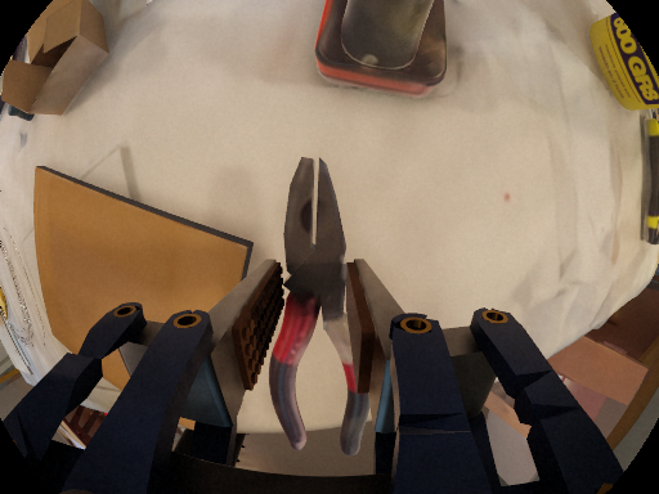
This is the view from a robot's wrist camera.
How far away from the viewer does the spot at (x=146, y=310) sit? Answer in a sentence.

Measured from the camera, the spot at (x=146, y=310) is 15.1 cm away.

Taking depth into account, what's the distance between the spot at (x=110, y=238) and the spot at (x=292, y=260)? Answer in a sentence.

Going straight from the spot at (x=110, y=238) to the spot at (x=292, y=260) covers 14.9 cm.

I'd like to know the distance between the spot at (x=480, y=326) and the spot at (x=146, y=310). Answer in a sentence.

The spot at (x=480, y=326) and the spot at (x=146, y=310) are 20.0 cm apart.

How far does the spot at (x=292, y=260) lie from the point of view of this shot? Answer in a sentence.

Seen from the camera, the spot at (x=292, y=260) lies at a depth of 10.3 cm.

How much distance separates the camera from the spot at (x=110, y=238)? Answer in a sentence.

Seen from the camera, the spot at (x=110, y=238) lies at a depth of 13.8 cm.

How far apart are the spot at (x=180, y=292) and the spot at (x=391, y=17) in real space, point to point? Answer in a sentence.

In the real scene, the spot at (x=180, y=292) and the spot at (x=391, y=17) are separated by 18.2 cm, point to point.

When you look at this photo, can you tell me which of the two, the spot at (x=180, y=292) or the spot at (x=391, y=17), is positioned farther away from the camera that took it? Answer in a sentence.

In terms of distance to the camera, between the spot at (x=180, y=292) and the spot at (x=391, y=17) the larger belongs to the spot at (x=180, y=292).

